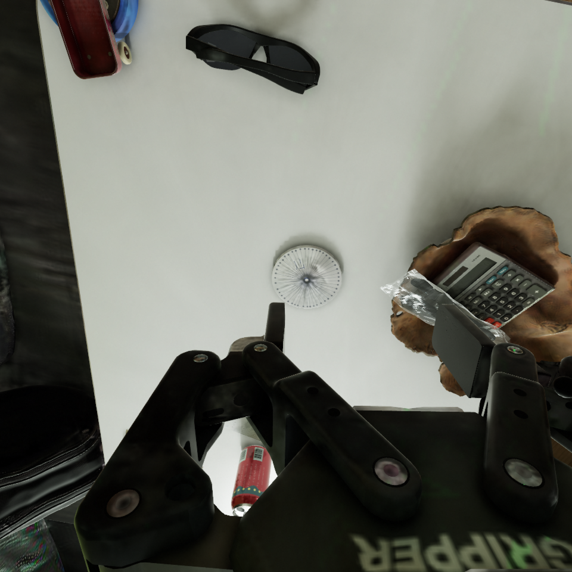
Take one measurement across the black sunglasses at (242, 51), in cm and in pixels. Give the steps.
Actual size ≈ 13.7 cm
Edge pixels: (187, 35), (319, 75)
Apparent size = √((319 - 187)² + (75 - 35)²) = 138 px
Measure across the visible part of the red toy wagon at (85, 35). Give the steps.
Actual size ≈ 5.2 cm
Edge pixels: (64, 43), (111, 27)
Apparent size = √((111 - 64)² + (43 - 27)²) = 50 px
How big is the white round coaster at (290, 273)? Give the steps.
Actual size ≈ 10.2 cm
Edge pixels: (271, 277), (342, 277)
Apparent size = 342 - 271 = 71 px
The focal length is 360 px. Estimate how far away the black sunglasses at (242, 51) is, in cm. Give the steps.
Distance = focal length × actual size / apparent size = 360 × 13.7 / 138 = 35.7 cm
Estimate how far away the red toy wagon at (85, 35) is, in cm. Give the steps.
Distance = focal length × actual size / apparent size = 360 × 5.2 / 50 = 37.4 cm
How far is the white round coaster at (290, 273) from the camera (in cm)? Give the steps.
Distance = focal length × actual size / apparent size = 360 × 10.2 / 71 = 51.7 cm
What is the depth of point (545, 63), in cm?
38.7
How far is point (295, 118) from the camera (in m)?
0.43
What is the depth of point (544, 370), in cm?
12.5
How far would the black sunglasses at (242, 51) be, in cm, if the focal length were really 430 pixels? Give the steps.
Distance = focal length × actual size / apparent size = 430 × 13.7 / 138 = 42.7 cm
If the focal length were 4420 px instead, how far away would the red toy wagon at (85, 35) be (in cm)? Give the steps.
Distance = focal length × actual size / apparent size = 4420 × 5.2 / 50 = 459.7 cm
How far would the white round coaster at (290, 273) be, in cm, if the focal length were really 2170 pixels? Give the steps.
Distance = focal length × actual size / apparent size = 2170 × 10.2 / 71 = 311.7 cm
